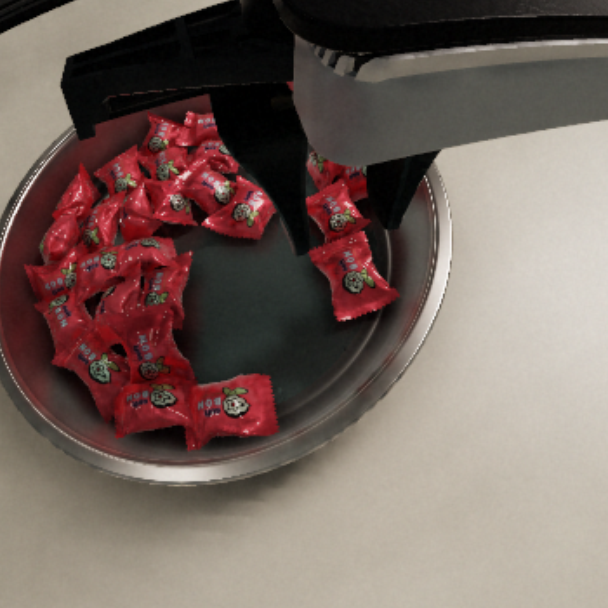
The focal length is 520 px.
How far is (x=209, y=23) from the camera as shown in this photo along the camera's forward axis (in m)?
0.144

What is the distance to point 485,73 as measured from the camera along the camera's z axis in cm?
6.3

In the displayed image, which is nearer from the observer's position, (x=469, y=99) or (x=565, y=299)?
(x=469, y=99)

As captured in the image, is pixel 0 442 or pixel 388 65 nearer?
pixel 388 65

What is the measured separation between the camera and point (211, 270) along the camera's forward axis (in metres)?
0.258

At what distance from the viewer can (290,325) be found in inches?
9.48

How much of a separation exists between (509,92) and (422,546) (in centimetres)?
18.3

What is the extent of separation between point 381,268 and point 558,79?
18.2cm

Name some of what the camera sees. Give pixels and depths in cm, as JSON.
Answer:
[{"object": "red candy", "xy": [351, 256], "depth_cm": 23.6}]

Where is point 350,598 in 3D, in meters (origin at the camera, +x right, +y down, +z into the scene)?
(0.016, 0.121, 0.187)

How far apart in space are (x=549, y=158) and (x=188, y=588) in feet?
0.974

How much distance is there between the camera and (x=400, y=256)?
0.811 ft

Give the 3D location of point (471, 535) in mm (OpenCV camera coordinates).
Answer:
(68, 98, 193)

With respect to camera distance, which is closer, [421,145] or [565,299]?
[421,145]

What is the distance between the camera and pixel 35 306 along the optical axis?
0.812ft

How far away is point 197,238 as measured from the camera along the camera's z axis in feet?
0.877

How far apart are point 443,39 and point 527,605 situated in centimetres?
21.3

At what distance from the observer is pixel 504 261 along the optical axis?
0.811ft
